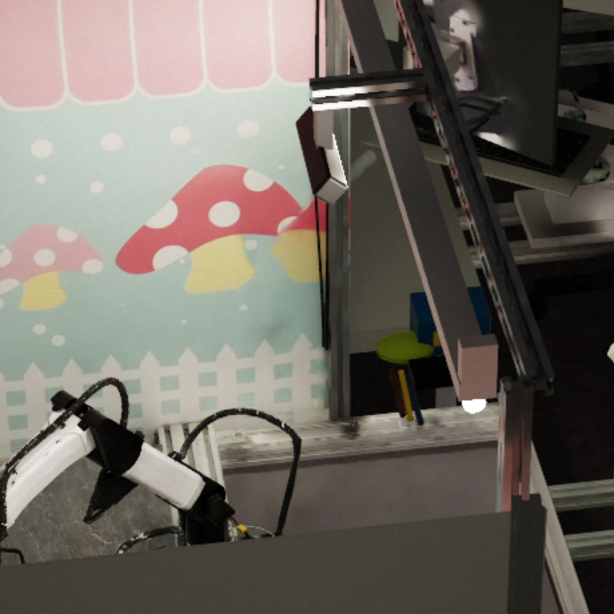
1. Point (485, 383): less than 1.3 meters from camera? (yes/no)
No
2. Which one is more in the foreground, point (159, 354) or point (383, 82)?
Point (383, 82)
3. camera to point (248, 244) distance pls
Measure in meters.
4.35 meters
4. Estimate, in the real 3D scene, the distance from point (461, 118) to point (248, 244). Measure in meters.
0.98 meters
5. Which object has the greater depth, point (434, 254) or point (142, 76)?
Point (142, 76)
